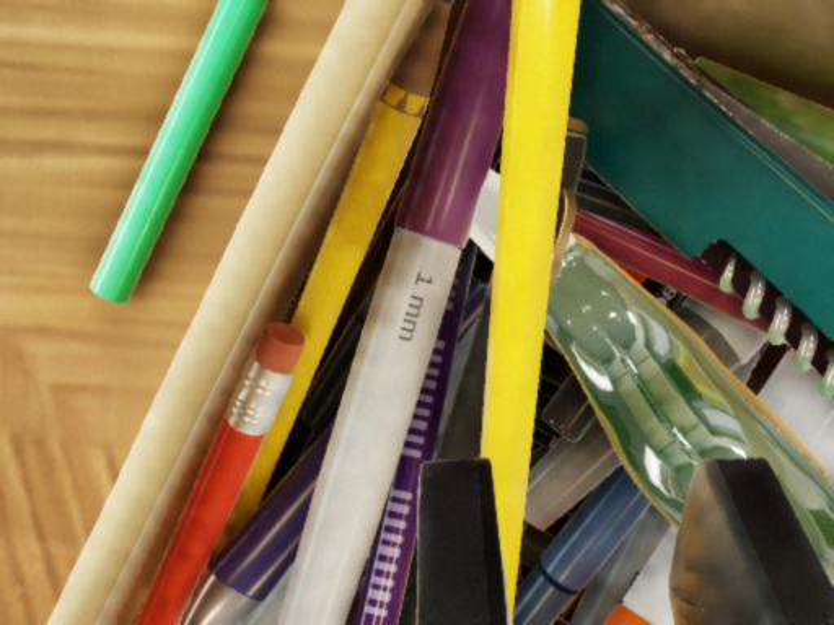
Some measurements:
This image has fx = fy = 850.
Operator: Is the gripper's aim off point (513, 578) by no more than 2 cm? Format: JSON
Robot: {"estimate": false}
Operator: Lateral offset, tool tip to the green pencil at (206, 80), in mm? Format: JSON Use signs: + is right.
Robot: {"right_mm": -61}
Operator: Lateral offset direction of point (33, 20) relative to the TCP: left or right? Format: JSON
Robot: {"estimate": "left"}
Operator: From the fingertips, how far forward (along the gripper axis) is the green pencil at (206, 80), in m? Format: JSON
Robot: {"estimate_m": 0.110}
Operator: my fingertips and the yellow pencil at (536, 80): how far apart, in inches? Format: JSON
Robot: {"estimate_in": 1.9}
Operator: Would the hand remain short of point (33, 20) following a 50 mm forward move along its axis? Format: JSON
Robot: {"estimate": true}
